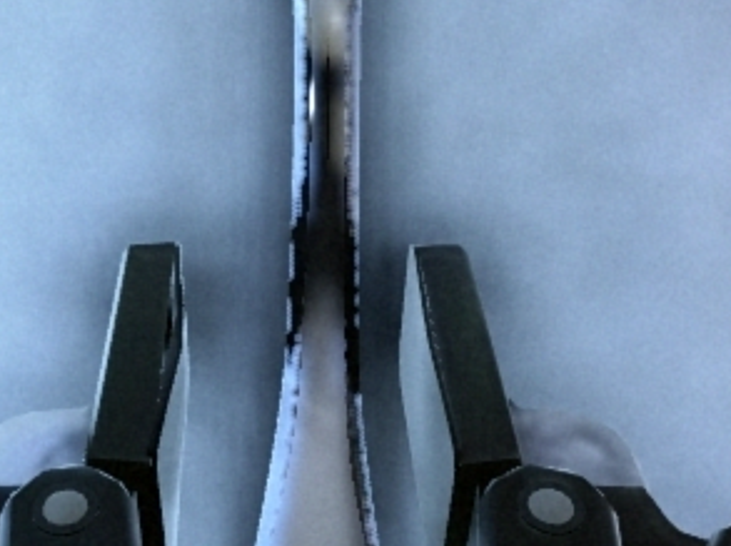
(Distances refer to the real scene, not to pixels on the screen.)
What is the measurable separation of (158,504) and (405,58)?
0.061 meters

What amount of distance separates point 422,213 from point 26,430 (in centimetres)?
5.8

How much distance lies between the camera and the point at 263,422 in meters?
0.159

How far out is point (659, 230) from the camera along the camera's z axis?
152mm

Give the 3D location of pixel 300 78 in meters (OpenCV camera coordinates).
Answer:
(-0.007, -0.022, 0.127)

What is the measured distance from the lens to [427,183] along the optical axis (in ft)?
0.483

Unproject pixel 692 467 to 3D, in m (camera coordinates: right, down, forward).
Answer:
(0.044, 0.026, 0.165)

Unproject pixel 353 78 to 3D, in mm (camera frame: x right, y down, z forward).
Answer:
(-1, -22, 128)

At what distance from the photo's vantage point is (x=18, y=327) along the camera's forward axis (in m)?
0.151

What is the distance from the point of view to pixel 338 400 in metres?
0.146

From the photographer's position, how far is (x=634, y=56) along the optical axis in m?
0.143

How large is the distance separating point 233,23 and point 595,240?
0.054 metres

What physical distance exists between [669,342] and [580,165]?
0.028m

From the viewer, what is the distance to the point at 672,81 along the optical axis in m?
0.145

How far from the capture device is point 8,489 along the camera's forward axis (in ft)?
0.362

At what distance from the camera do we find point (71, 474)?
0.105 meters
